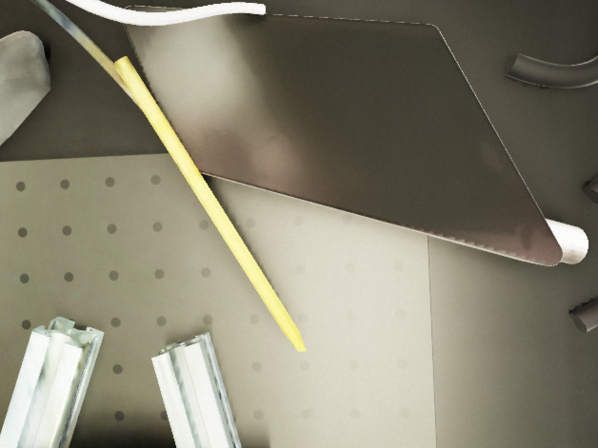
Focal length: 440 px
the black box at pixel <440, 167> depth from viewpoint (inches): 8.1
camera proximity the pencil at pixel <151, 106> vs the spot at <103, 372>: pencil at pixel <151, 106>
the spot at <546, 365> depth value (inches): 9.2
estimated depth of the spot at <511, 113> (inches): 9.2
